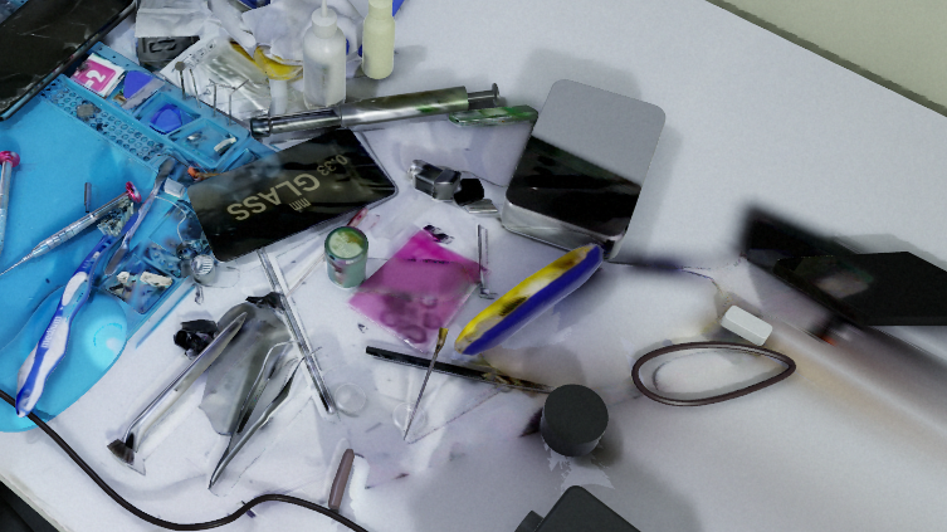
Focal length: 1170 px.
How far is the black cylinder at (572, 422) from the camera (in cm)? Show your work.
Real size ≈ 4.8 cm
Opposite edges: (562, 455), (585, 386)
Apparent size = √((585 - 562)² + (455 - 386)²) = 73 px
Depth = focal length × real size / apparent size = 1170 × 4.8 / 73 = 76.9 cm
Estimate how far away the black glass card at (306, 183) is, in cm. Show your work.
Real size ≈ 14.7 cm
Opposite edges: (201, 226), (372, 157)
Apparent size = √((372 - 201)² + (226 - 157)²) = 184 px
Depth = focal length × real size / apparent size = 1170 × 14.7 / 184 = 93.5 cm
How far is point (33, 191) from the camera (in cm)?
90.6
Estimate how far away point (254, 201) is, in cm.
89.0
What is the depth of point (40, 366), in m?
0.785
